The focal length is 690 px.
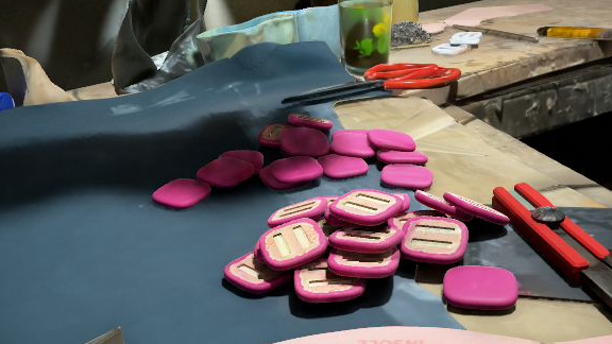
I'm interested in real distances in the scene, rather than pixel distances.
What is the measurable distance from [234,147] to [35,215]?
0.18 metres

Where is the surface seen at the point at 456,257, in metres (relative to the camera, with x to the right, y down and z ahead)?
(0.088, 0.050, 0.405)

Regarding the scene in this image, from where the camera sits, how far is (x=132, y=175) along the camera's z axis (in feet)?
1.93

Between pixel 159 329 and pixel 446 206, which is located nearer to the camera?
pixel 159 329

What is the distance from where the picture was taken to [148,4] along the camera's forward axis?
2.955ft

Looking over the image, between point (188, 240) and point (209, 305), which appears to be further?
point (188, 240)

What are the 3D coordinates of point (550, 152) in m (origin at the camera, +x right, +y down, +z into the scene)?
(0.560, -0.045, 1.586)

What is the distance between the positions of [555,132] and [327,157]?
1138mm

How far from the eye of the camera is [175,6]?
0.91 m

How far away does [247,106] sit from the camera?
715 mm

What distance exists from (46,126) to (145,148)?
14.2 cm

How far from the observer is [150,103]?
2.523 ft

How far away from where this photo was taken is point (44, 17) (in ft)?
3.19

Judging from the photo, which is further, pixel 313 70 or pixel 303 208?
pixel 313 70

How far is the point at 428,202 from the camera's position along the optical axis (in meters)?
0.45

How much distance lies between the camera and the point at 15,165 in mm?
637

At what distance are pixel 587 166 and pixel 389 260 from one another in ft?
4.65
